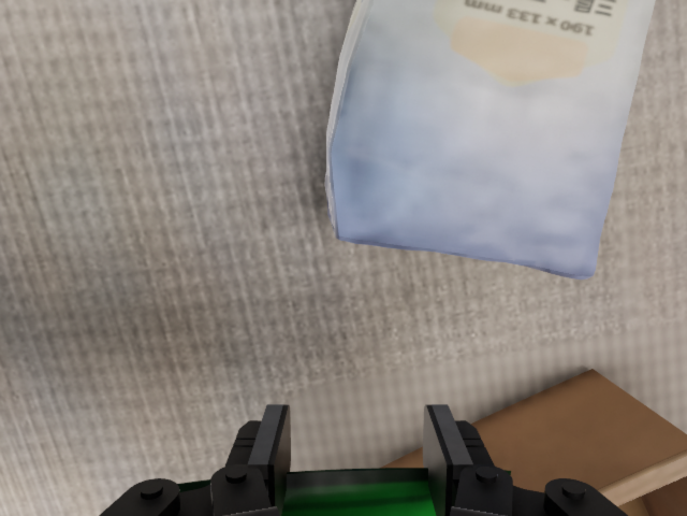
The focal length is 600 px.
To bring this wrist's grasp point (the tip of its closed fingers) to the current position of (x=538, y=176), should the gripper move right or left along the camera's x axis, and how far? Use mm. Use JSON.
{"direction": "right", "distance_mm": 69}

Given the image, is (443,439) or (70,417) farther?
(70,417)

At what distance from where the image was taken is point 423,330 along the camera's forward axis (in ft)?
1.119

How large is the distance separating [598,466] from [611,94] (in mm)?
160

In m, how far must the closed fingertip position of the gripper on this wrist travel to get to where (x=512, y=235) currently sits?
0.101

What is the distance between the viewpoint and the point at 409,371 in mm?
347

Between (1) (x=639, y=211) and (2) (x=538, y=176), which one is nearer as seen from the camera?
(2) (x=538, y=176)

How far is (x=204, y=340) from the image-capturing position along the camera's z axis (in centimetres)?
33.9

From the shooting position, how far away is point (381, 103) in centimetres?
23.0

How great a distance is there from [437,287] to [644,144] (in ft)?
0.437

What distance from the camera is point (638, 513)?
370mm

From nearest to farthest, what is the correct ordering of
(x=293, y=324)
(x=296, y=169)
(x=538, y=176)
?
(x=538, y=176) → (x=296, y=169) → (x=293, y=324)

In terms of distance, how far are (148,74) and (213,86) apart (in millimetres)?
33

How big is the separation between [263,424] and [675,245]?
27.0 centimetres

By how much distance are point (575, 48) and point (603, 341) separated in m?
0.194

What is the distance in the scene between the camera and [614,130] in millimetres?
218

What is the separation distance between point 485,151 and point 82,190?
0.700 ft

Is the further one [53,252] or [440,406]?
[53,252]

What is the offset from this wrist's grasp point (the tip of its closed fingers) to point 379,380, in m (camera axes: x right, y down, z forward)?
(0.017, 0.016, 0.167)

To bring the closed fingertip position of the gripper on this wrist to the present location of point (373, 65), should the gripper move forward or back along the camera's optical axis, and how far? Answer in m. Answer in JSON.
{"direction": "forward", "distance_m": 0.046}

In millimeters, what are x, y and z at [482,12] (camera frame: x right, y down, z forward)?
(49, -86, 209)

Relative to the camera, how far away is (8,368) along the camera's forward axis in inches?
13.41

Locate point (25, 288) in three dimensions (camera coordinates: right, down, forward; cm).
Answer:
(-17.5, 1.7, 33.0)

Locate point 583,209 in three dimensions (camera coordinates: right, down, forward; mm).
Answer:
(90, -18, 225)

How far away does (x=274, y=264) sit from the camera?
0.330m

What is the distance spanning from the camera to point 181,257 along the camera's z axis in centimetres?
32.7

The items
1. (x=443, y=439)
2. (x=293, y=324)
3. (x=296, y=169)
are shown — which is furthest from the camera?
(x=293, y=324)
